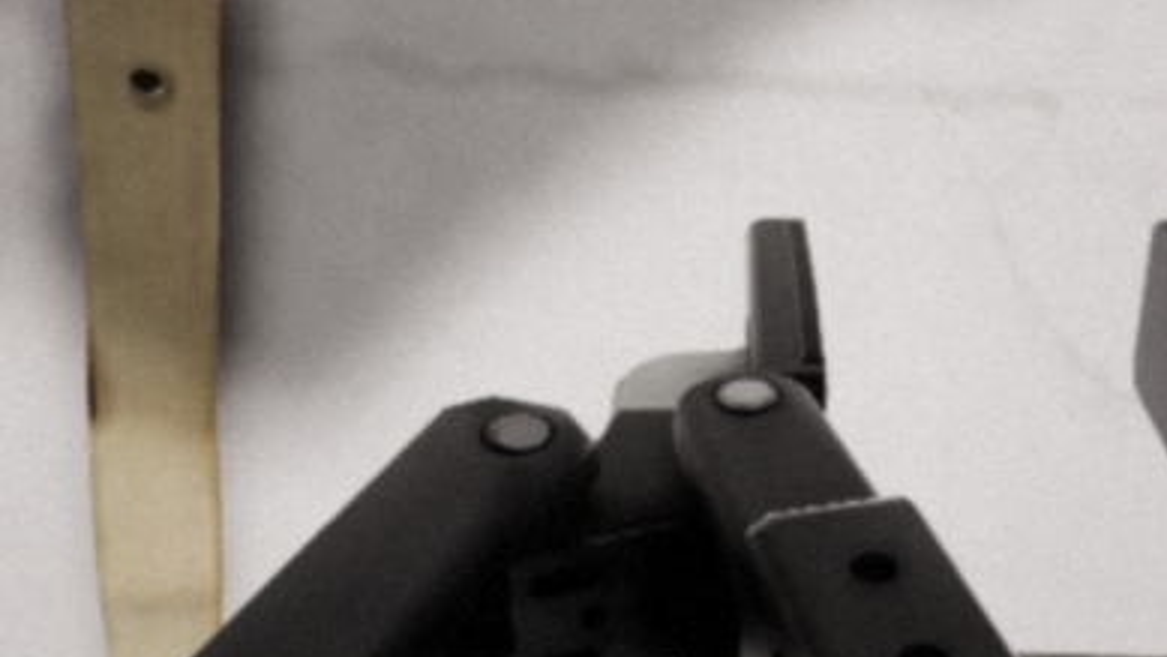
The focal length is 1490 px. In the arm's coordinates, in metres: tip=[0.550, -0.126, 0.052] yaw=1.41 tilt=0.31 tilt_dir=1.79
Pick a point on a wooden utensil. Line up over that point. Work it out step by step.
Wooden utensil: pixel (166, 274)
Spot straight below the gripper: (666, 59)
Error right in the picture ≈ -0.093 m
Error up in the picture ≈ -0.032 m
Picture right, in the arm's axes = (cos(yaw), sin(yaw)) = (cos(1.41), sin(1.41)) = (0.160, 0.987)
Picture up, in the arm's axes = (-sin(yaw), cos(yaw)) = (-0.987, 0.160)
Move = error right * picture right + error up * picture up = -0.093 * (0.160, 0.987) + (-0.032) * (-0.987, 0.160) = (0.017, -0.097) m
New position = tip + move = (0.550, -0.126) + (0.017, -0.097) = (0.567, -0.223) m
Length of the move = sqrt(0.017^2 + (-0.097)^2) = 0.098 m
Lined up already (within 0.02 m)? 0.098 >= 0.02, so no
